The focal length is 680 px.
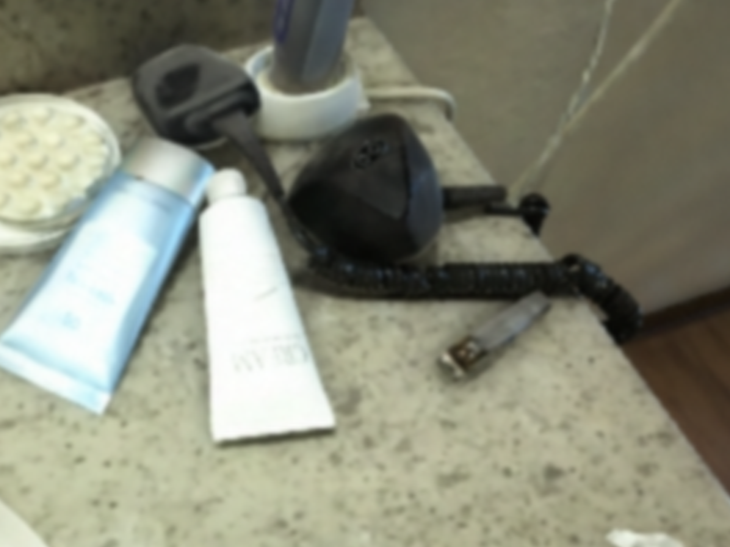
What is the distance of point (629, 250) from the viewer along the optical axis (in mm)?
1006

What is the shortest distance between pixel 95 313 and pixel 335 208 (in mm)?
105

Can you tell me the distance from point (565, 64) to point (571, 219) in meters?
0.280

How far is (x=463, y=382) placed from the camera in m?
0.284

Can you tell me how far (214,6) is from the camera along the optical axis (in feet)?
1.114

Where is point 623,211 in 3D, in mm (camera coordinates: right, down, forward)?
(261, -59, 883)

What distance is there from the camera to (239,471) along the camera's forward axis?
241 millimetres

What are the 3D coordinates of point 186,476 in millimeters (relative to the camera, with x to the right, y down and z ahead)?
(-65, 75, 234)

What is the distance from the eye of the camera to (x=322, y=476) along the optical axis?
248 mm

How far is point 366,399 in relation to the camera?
0.270 metres

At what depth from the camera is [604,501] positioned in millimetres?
270

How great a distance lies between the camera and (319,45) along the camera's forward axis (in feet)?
1.007
